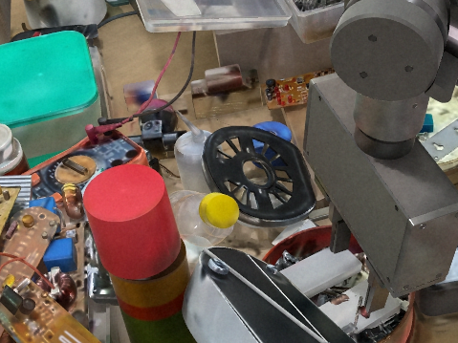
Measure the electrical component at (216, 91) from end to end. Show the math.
Real span: about 8.3 cm
Edge pixels: (192, 96), (258, 83)
Span in the image = sqrt((258 - 192)^2 + (96 - 83)^2) = 67 px
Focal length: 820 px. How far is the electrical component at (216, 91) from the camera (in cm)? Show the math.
Distance = focal length * real span / span in the image = 820 * 8.3 / 67 = 101.6 cm
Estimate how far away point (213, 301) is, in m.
0.588
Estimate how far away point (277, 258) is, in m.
0.776
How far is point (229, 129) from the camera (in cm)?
85.9
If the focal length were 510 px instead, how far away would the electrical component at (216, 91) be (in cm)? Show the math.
Distance = focal length * real span / span in the image = 510 * 8.3 / 67 = 63.2 cm
